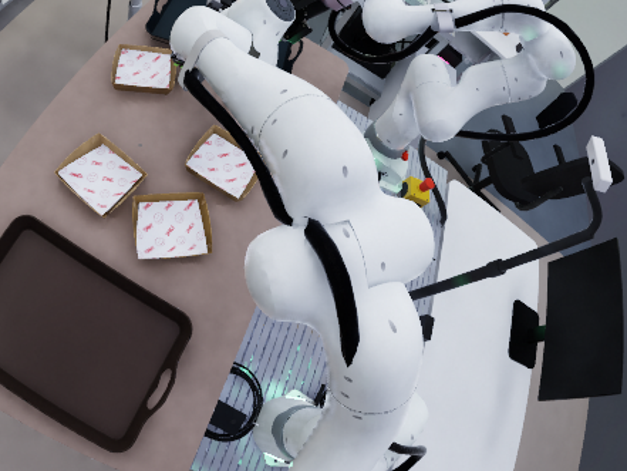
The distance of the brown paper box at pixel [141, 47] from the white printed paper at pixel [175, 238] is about 18.9in.
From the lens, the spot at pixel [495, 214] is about 60.0in away.
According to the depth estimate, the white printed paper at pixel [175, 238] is 29.4in from the camera.
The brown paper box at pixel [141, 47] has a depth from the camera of 32.2in.
